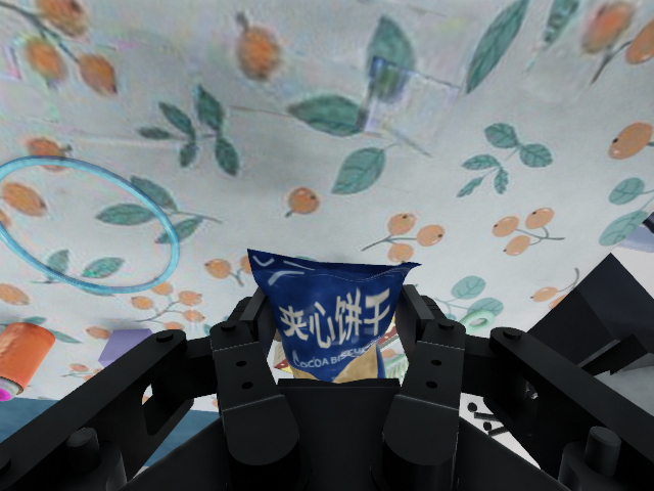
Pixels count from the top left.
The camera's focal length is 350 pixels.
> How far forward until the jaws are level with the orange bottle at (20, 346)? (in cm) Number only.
14.3
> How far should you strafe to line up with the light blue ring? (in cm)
left: 16.3
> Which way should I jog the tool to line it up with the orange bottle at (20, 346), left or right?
left
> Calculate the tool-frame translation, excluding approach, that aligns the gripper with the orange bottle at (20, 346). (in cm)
left: 29.2, then down: 10.5
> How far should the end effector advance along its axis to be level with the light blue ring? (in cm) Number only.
8.2
